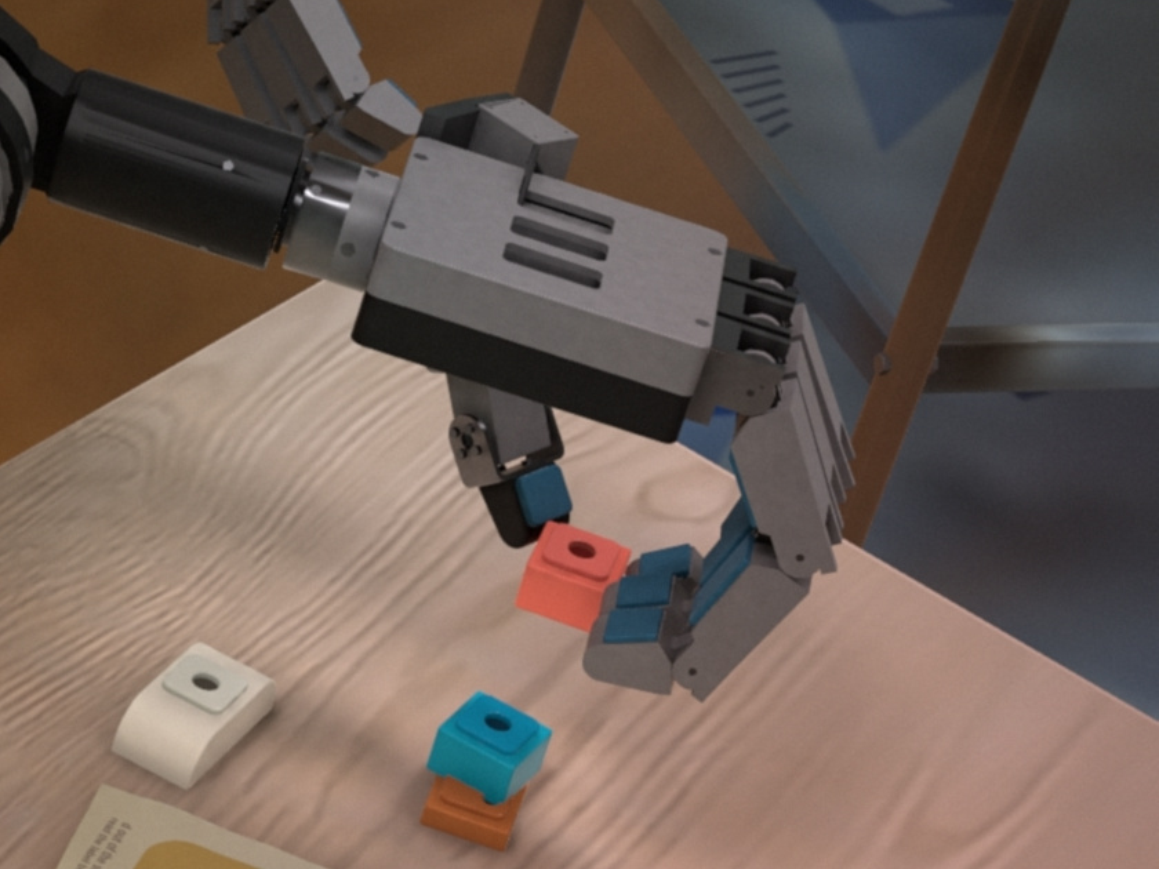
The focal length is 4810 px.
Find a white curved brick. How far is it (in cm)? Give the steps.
Pixel: (217, 716)
Endpoints: (156, 678), (228, 750)
Size in the image = √((228 - 156)² + (750 - 678)²) = 102 px
Physical size ≈ 3.6 cm
Depth = focal length · physical size / size in the image = 4810 · 3.6 / 102 = 169.8 cm
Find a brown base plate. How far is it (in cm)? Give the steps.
Pixel: (497, 821)
Endpoints: (430, 787), (515, 816)
Size in the image = √((515 - 430)² + (816 - 787)²) = 90 px
Physical size ≈ 3.2 cm
Depth = focal length · physical size / size in the image = 4810 · 3.2 / 90 = 171.0 cm
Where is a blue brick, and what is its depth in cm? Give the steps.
Pixel: (472, 746)
Endpoints: (468, 786), (512, 706)
Size in the image = √((512 - 468)² + (786 - 706)²) = 91 px
Physical size ≈ 3.4 cm
Depth = focal length · physical size / size in the image = 4810 · 3.4 / 91 = 179.7 cm
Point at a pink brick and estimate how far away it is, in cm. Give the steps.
Pixel: (556, 574)
Endpoints: (557, 620), (588, 532)
Size in the image = √((588 - 557)² + (620 - 532)²) = 93 px
Physical size ≈ 3.4 cm
Depth = focal length · physical size / size in the image = 4810 · 3.4 / 93 = 175.8 cm
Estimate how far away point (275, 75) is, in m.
2.198
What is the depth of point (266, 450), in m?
1.884
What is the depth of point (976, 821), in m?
1.797
